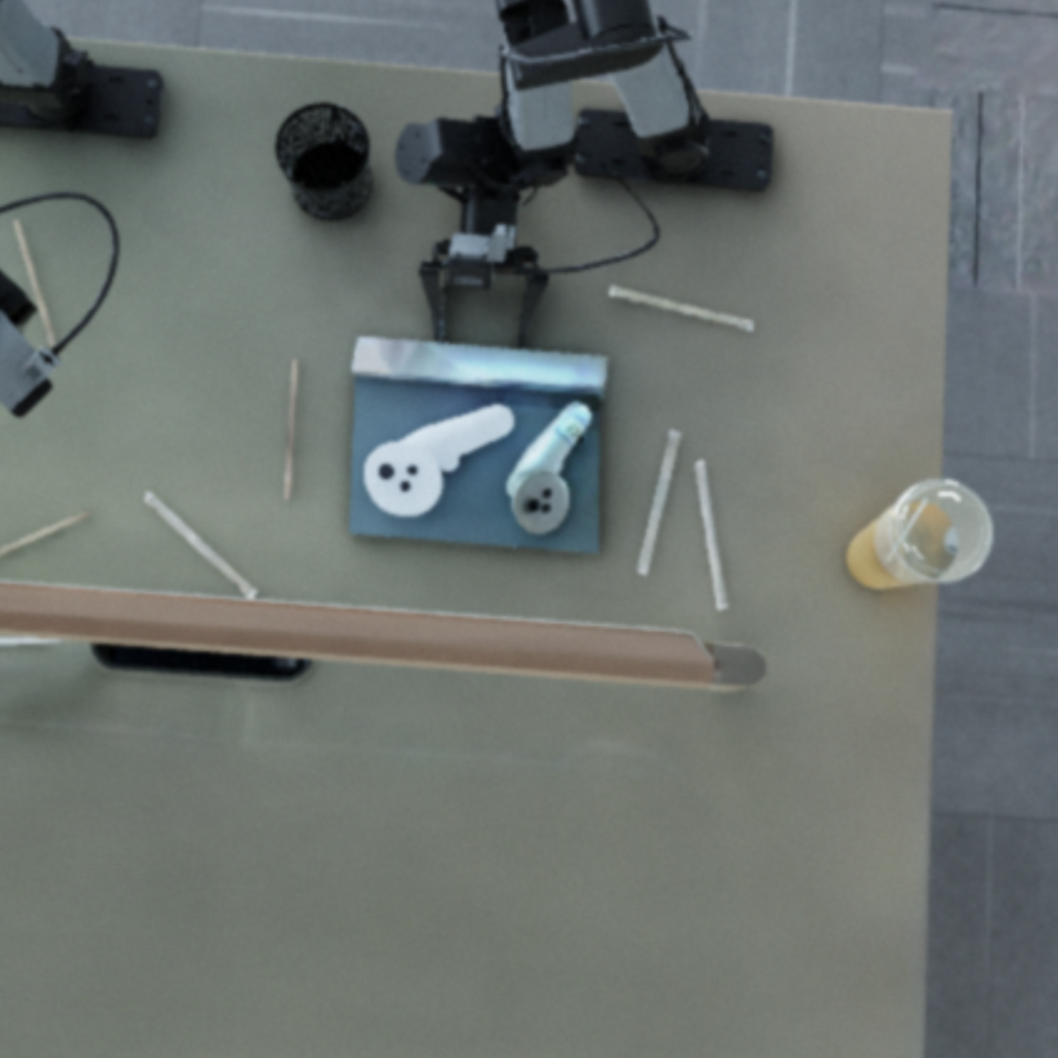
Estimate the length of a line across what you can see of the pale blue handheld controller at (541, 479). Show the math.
Actual span: about 11.7 cm
Edges: (528, 531), (557, 416)
Span in the image = sqrt((557 - 528)^2 + (531 - 416)^2) = 119 px
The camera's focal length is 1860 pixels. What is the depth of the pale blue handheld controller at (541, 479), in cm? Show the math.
Distance from the camera = focal length * actual span / span in the image = 1860 * 11.7 / 119 = 182.9 cm
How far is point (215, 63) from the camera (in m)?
1.89
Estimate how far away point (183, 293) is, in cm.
184.1
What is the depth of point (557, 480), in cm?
178.0
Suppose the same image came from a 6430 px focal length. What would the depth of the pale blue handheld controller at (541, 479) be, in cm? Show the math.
Distance from the camera = focal length * actual span / span in the image = 6430 * 11.7 / 119 = 632.2 cm
